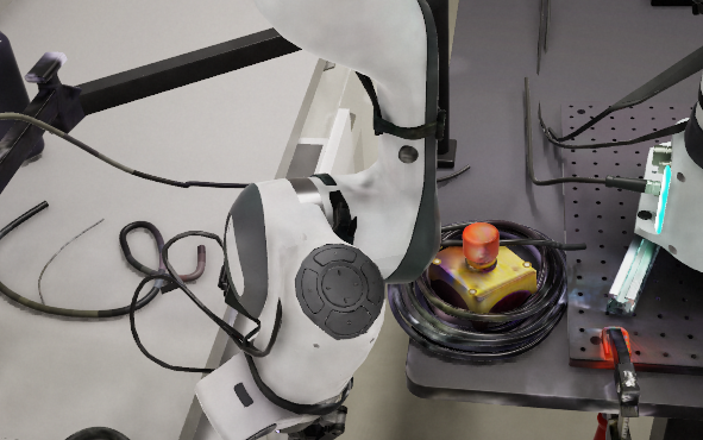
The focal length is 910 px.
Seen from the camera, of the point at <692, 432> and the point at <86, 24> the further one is the point at <86, 24>.
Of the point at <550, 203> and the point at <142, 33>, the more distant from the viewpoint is the point at <142, 33>.
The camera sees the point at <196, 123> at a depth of 1.3 metres.
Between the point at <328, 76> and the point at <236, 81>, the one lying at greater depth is the point at <328, 76>.
